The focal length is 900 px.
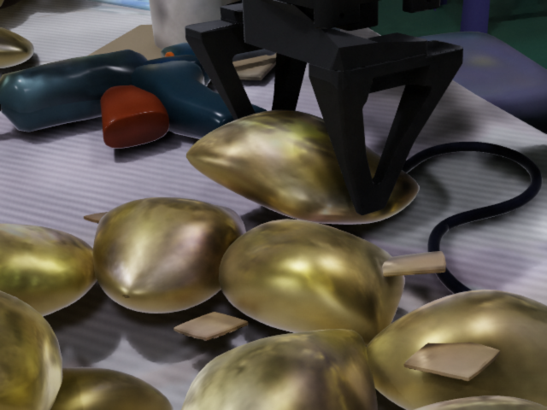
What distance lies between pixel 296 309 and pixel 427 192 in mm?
163

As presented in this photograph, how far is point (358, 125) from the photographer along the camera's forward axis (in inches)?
14.40

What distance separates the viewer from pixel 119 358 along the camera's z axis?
1.175 feet

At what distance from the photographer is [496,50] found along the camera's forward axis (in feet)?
4.66

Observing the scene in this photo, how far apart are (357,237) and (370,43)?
0.07 metres

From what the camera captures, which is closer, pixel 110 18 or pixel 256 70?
pixel 256 70

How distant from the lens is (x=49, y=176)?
51.0 centimetres

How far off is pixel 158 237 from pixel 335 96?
0.09m

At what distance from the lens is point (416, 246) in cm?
42.0

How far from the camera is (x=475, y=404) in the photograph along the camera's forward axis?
0.25 m

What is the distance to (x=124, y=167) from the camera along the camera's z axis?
1.687 ft

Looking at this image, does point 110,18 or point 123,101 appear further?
point 110,18

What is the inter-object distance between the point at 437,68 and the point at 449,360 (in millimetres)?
141

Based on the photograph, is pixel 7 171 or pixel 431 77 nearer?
pixel 431 77

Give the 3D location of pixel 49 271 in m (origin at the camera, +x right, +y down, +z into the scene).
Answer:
(-0.086, 0.026, 0.347)

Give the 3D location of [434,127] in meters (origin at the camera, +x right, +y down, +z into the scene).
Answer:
(0.096, -0.046, 0.538)

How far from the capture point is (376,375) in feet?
0.99

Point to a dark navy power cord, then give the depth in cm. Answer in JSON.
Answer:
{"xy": [507, 154], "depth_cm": 49.1}
